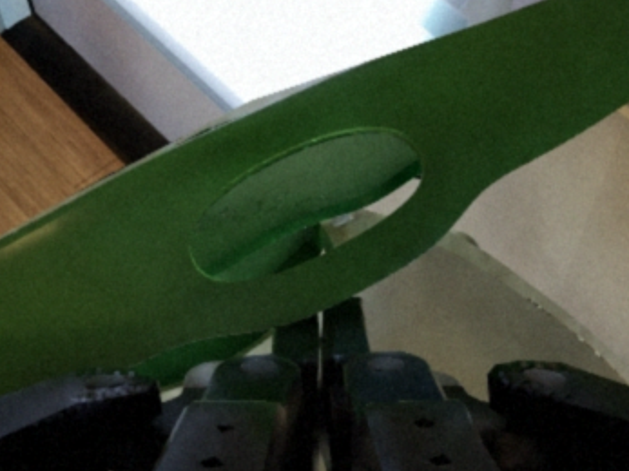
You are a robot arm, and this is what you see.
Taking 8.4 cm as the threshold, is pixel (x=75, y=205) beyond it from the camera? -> Yes
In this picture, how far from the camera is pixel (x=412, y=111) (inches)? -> About 7.5 in.
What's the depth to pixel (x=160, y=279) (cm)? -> About 17.5 cm.
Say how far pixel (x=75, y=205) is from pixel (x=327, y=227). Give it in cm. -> Best guess: 22.1 cm.
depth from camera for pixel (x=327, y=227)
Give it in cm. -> 39.8 cm from the camera.
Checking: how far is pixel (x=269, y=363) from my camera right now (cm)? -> 14.7 cm or so.
